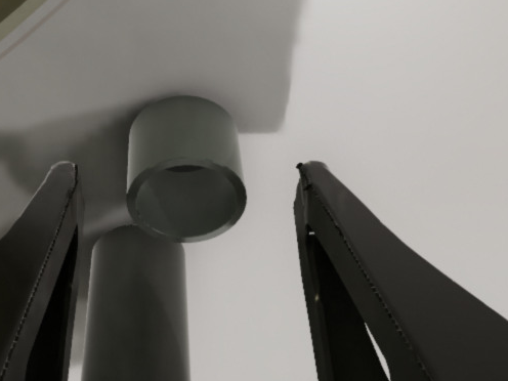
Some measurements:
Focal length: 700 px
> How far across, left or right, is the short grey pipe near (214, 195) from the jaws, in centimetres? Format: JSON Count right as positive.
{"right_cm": 0.6}
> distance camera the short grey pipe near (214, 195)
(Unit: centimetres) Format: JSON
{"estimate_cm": 16.4}
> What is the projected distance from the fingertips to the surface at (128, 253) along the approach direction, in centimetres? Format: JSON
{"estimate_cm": 0.8}
